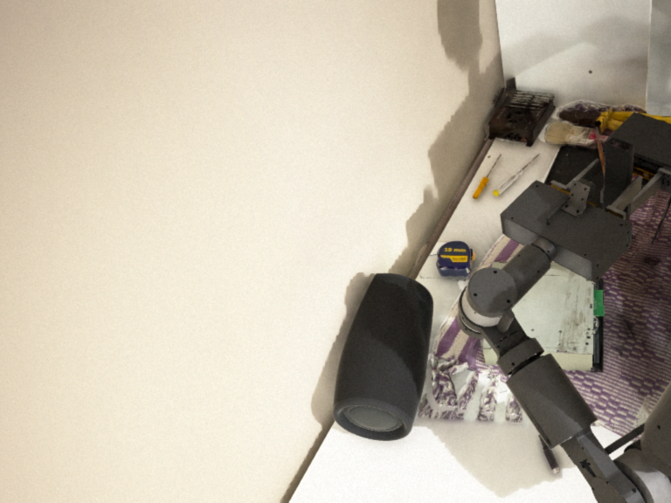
For this image, determine the depth of the black speaker at [393, 304]. Reply in plain English.
The black speaker at [393, 304] sits about 107.2 cm away.
For this image, determine the depth of the wide paint stained brush at [576, 132]. Reply in plain English.
The wide paint stained brush at [576, 132] sits about 137.3 cm away.
For this image, determine the depth of the point at [201, 334]. Reply in plain English.
The point at [201, 334] sits about 82.7 cm away.
